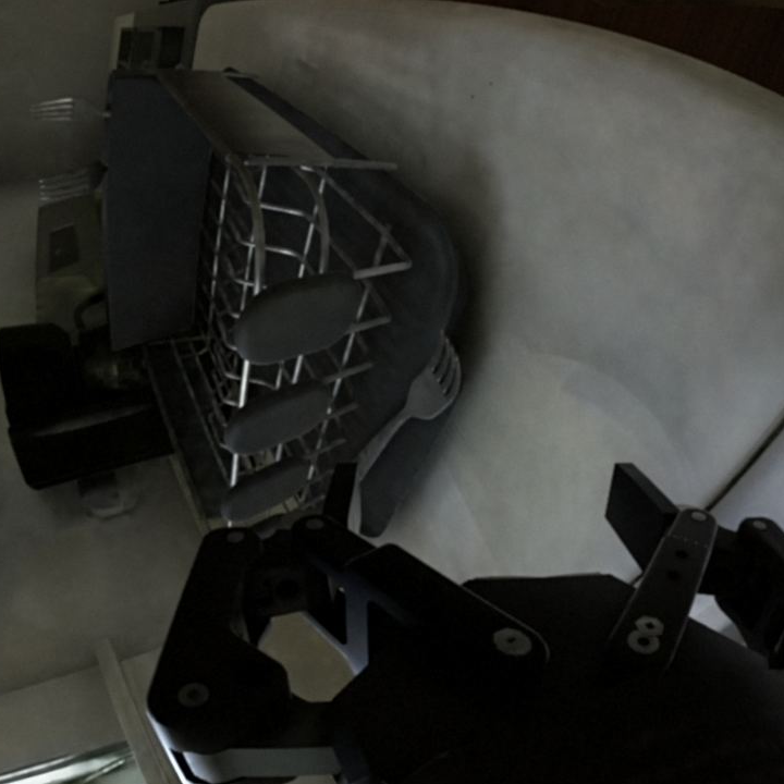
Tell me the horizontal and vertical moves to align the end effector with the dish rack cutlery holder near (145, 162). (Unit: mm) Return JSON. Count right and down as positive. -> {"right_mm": -256, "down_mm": -172}
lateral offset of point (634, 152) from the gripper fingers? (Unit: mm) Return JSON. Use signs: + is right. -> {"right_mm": 67}
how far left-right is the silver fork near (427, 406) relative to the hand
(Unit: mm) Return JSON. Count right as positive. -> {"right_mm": -12}
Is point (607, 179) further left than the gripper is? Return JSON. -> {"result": false}
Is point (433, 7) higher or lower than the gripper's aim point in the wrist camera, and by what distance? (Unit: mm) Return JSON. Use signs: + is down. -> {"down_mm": -238}
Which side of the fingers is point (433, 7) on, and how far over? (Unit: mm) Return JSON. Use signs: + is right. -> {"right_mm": -7}
